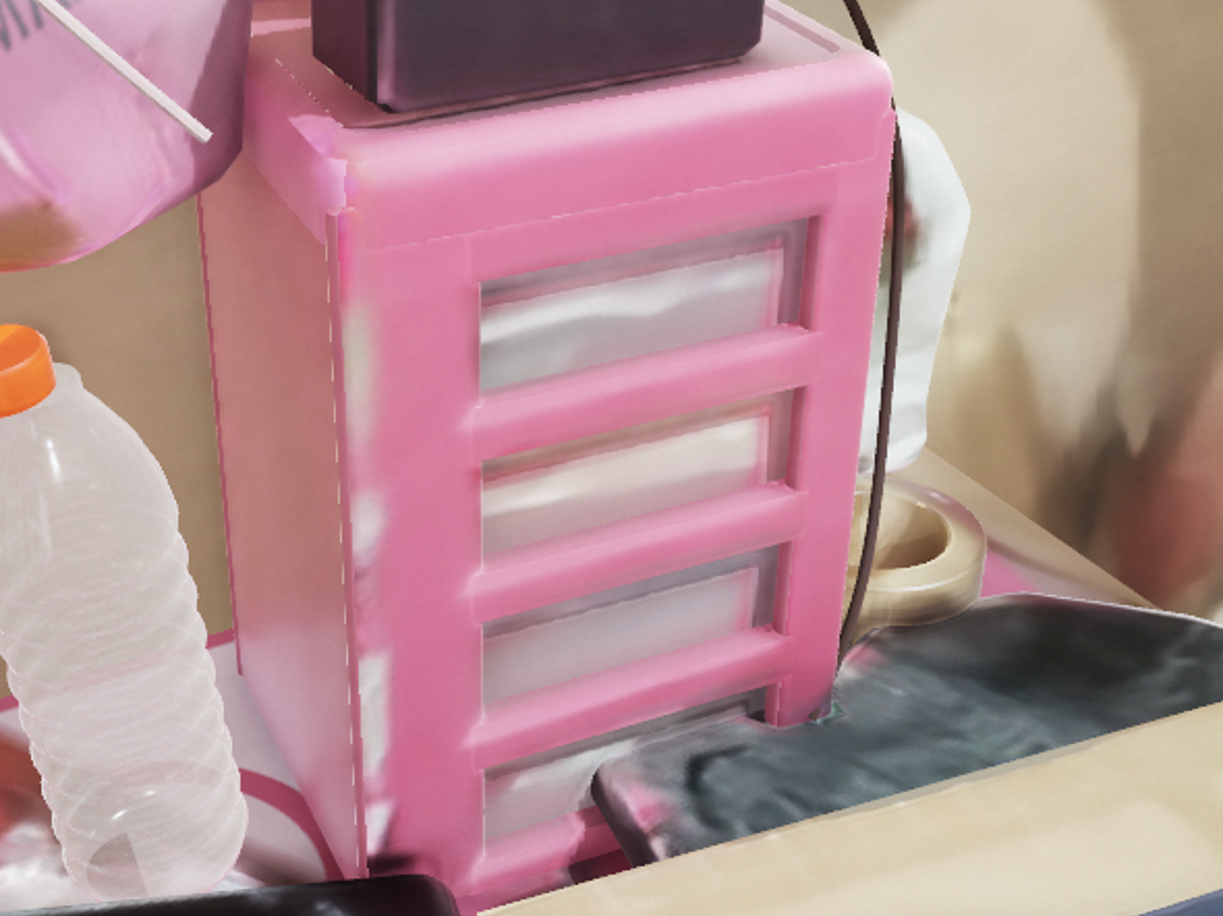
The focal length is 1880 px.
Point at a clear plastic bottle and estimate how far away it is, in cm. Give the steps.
Location: (86, 566)
Edges: (4, 657), (198, 611)
Span in the image = √((198 - 4)² + (657 - 611)²) = 199 px
Physical span ≈ 6.0 cm
Distance from the camera = focal length · physical span / span in the image = 1880 · 6.0 / 199 = 56.7 cm
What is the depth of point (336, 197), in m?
0.498
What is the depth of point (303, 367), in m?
0.557
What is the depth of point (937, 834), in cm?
59.2
